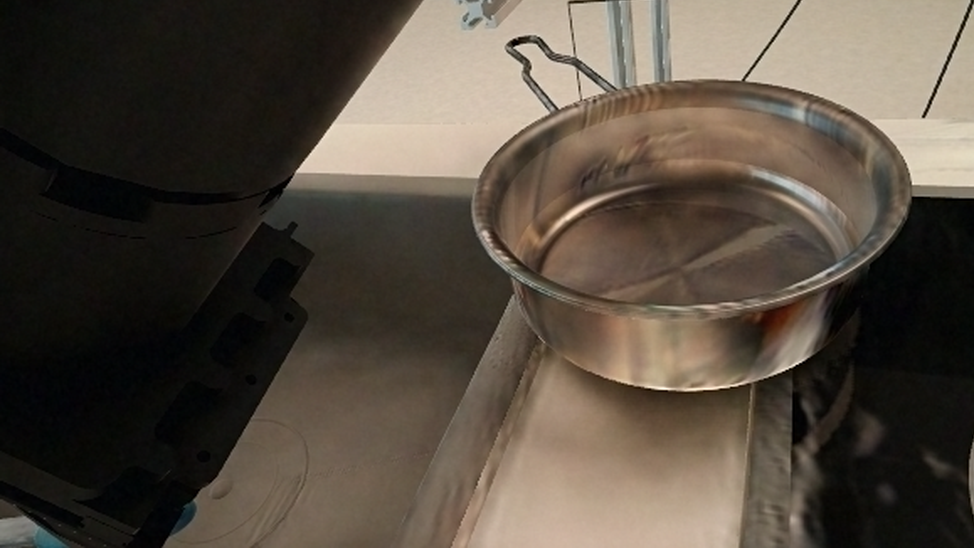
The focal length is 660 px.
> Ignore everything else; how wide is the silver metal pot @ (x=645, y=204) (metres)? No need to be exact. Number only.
0.09
